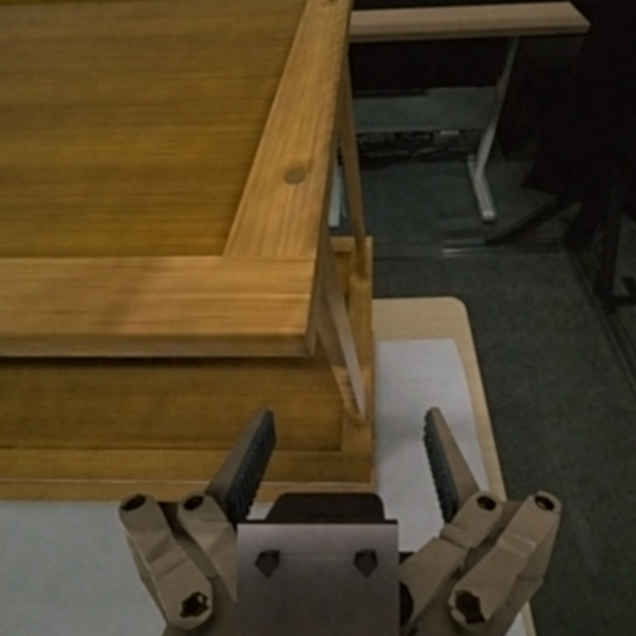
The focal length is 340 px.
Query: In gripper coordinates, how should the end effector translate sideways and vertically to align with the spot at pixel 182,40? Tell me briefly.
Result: Shift 2.8 inches to the left and 6.7 inches up.
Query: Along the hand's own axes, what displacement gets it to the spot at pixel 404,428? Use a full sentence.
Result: Expressed in the hand's own frame, the displacement to the spot at pixel 404,428 is 2.3 inches to the right, 6.3 inches down and 8.0 inches forward.
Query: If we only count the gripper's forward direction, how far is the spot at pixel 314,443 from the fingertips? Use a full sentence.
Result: Measured along the approach axis, the fingertips are short of the spot at pixel 314,443 by 1.4 inches.
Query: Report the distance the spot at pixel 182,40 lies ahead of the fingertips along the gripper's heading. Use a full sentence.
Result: The approach-axis offset between the TCP and the spot at pixel 182,40 is 1.0 inches.
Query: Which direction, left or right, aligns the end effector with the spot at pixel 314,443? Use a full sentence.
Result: Relative to my fingers, the spot at pixel 314,443 is on my left.
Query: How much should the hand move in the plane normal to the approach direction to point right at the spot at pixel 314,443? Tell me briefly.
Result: It's 1.1 inches to the left and 1.9 inches down.
